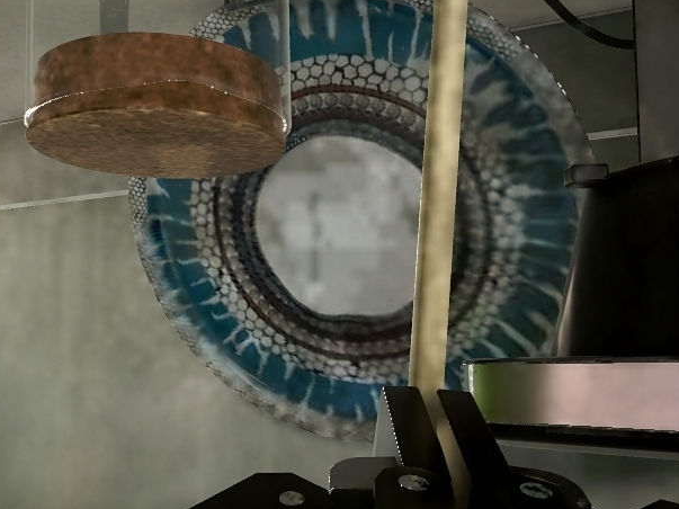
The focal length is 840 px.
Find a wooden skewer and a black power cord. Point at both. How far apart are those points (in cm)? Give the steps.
Wooden skewer: pixel (432, 221), depth ≈ 16.1 cm
Black power cord: pixel (606, 37), depth ≈ 59.0 cm
Difference in the image plane ≈ 27.8 cm
Depth difference = 59.0 − 16.1 = 42.9 cm
Total distance = √(difference in the image plane² + depth difference²) = √(27.8² + 42.9²) = 51.1 cm
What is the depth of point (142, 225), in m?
0.81
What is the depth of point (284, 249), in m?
0.77
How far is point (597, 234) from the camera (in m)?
0.36
